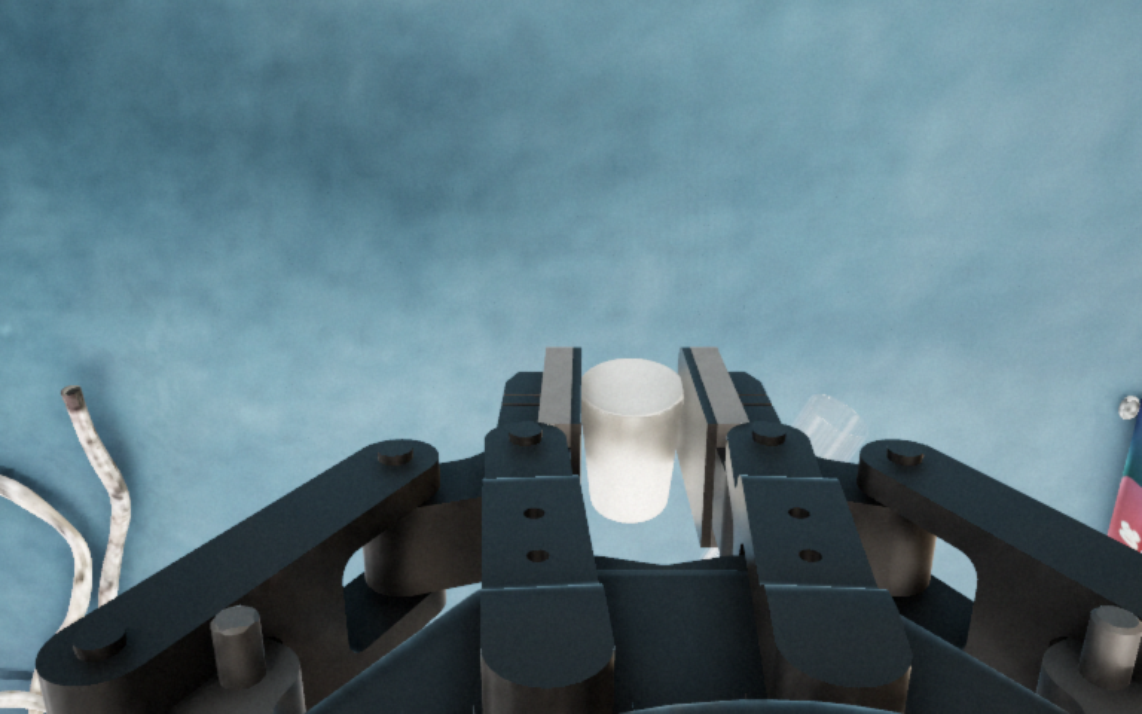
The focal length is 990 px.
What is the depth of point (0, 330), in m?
0.28
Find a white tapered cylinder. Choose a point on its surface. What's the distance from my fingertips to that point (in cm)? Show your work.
Where the fingertips would meet: pixel (630, 409), depth: about 18.3 cm
White tapered cylinder: pixel (622, 403), depth: about 17.7 cm
Ahead = object depth - fingertip depth = 17.7 - 18.3 = -0.6 cm
Right of the fingertips: about -0.2 cm
Down from the fingertips: about -0.1 cm
Total distance = sqrt(ahead^2 + right^2 + down^2) = sqrt((-0.6)^2 + (-0.2)^2 + (-0.1)^2) = 0.6 cm
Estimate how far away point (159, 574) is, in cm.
11.2
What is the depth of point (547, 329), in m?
0.28
